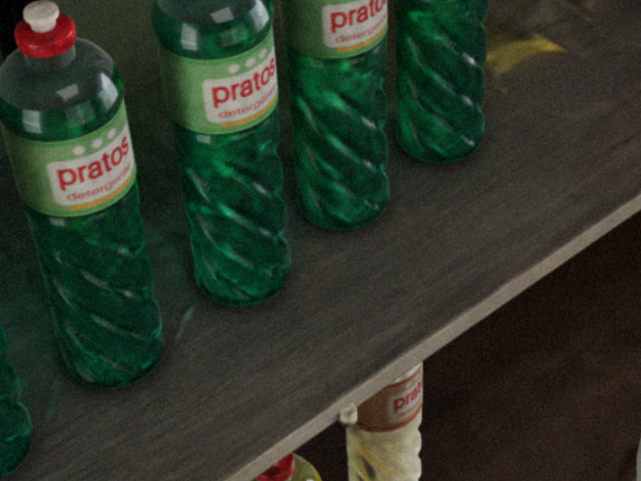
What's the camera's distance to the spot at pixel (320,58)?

Depth: 82.5cm.

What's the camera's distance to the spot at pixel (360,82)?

Depth: 83.8cm.

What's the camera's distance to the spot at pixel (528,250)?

Depth: 89.8cm.

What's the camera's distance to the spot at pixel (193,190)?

Depth: 81.7cm.

